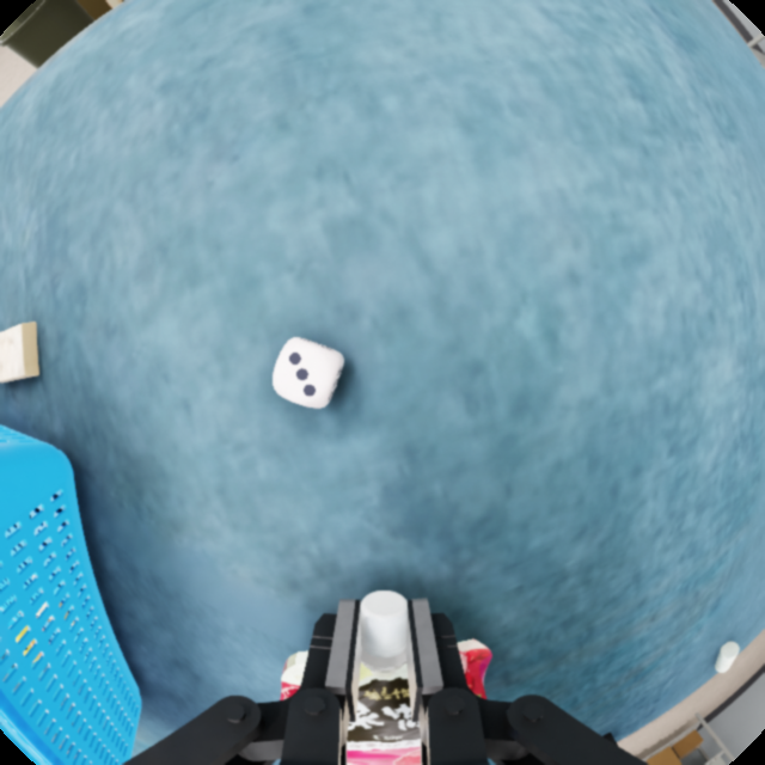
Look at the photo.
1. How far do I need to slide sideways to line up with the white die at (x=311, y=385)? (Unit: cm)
Left: 2.0 centimeters.
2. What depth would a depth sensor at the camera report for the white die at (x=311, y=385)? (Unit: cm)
9.9 centimeters.
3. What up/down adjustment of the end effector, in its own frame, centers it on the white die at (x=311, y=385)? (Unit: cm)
Up: 7.8 centimeters.
